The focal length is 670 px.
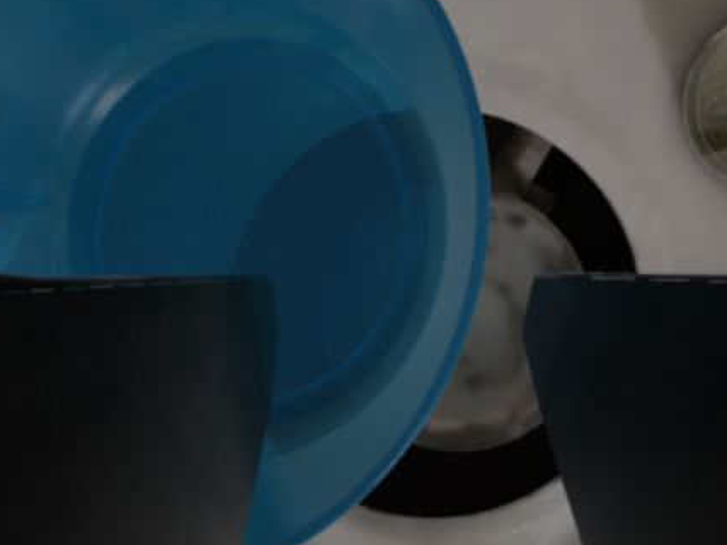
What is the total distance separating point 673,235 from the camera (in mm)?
165

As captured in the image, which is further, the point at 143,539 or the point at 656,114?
the point at 656,114

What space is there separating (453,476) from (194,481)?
185mm

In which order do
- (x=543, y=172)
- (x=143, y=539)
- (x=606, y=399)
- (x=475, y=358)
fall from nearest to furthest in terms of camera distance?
(x=143, y=539) < (x=606, y=399) < (x=475, y=358) < (x=543, y=172)

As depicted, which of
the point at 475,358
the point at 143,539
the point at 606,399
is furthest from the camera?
the point at 475,358

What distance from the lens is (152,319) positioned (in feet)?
0.145

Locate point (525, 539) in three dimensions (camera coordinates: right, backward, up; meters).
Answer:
(0.041, -0.171, -0.067)

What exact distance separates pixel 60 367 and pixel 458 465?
8.26 inches

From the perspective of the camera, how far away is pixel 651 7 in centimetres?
16.2

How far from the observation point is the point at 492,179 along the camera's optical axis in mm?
175

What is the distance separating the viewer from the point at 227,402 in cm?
6.6

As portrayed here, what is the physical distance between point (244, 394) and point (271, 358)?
1.8 cm

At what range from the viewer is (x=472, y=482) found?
22.8 centimetres

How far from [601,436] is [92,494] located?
5.1 centimetres

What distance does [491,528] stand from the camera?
0.170 meters

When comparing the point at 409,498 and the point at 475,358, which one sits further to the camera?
the point at 409,498

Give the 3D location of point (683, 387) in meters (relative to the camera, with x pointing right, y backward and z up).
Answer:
(0.025, -0.052, -0.009)

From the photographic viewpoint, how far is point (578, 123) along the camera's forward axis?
0.162m

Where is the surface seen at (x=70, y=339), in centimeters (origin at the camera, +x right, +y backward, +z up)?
(-1.4, -3.3, -0.3)

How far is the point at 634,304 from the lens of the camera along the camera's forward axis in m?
0.060

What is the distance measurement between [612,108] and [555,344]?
0.102 meters

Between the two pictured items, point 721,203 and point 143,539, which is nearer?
point 143,539
